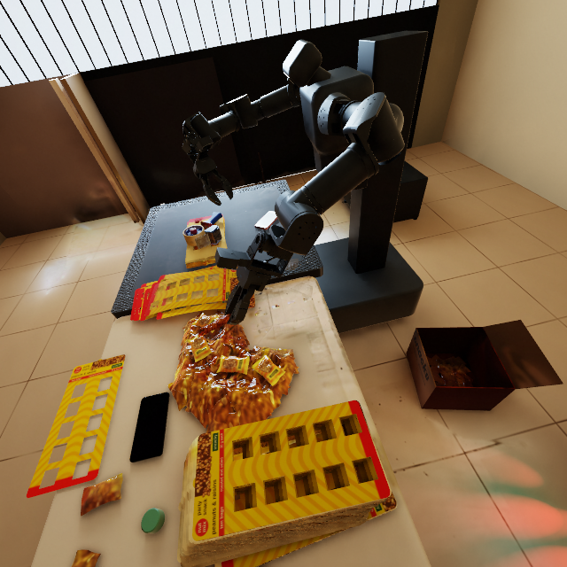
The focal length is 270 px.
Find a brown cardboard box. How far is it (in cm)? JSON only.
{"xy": [500, 364], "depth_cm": 118.2}
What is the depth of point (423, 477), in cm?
113.5
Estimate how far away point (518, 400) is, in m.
1.289
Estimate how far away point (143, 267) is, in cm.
114.3
